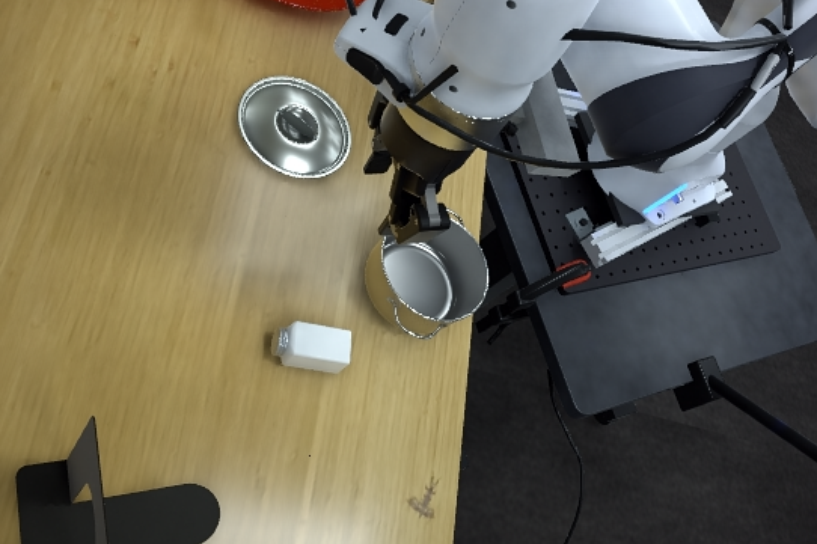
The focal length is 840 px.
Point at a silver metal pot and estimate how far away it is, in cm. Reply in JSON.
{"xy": [398, 279], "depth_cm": 87.5}
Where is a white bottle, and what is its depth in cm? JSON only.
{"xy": [330, 348], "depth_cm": 77.0}
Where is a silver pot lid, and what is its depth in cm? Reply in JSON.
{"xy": [321, 137], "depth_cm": 88.4}
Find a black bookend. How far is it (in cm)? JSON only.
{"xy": [118, 528], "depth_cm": 65.6}
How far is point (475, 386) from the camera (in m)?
1.87
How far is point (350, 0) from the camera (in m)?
0.58
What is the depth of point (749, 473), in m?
2.20
